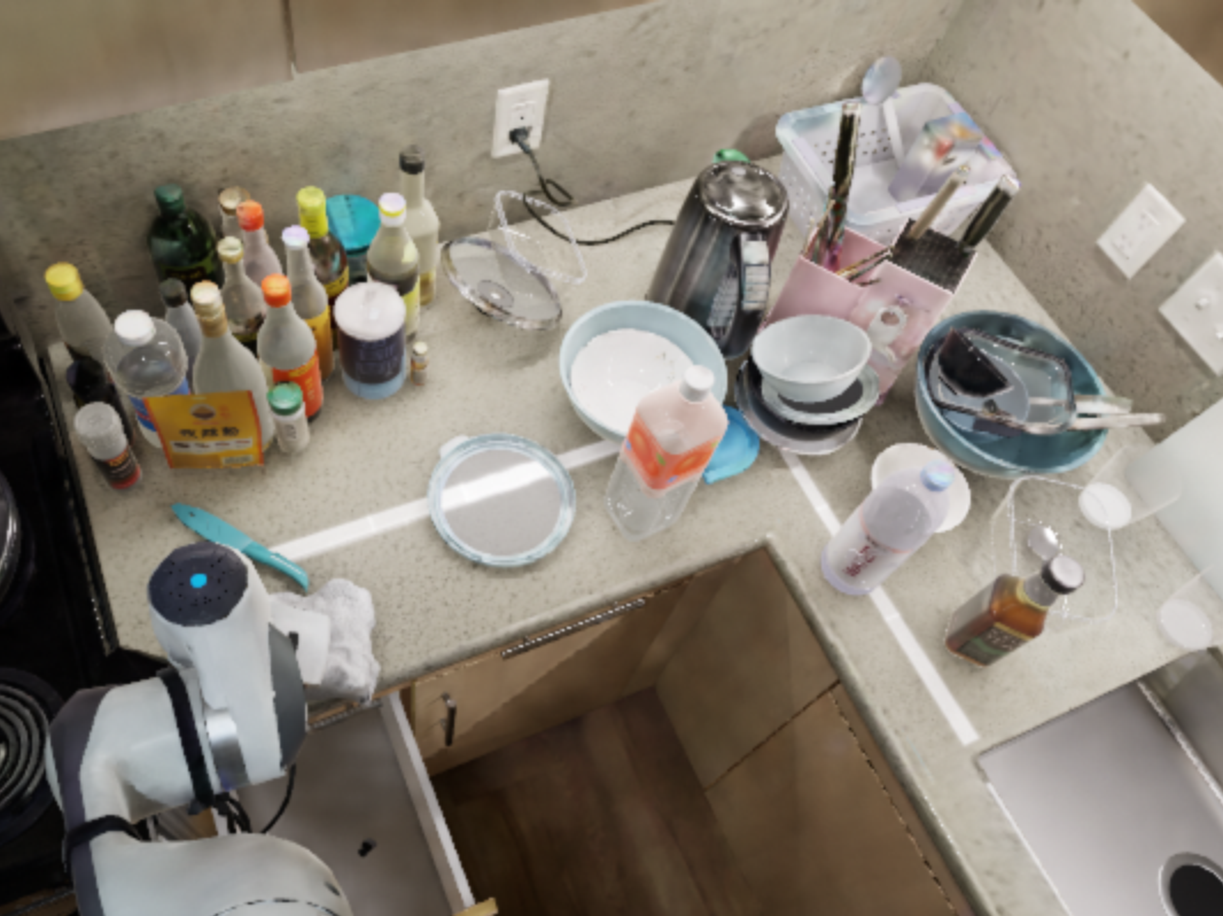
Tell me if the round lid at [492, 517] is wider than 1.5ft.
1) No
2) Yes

1)

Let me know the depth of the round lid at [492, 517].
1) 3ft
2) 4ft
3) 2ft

2)

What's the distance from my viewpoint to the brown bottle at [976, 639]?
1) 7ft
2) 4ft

2)

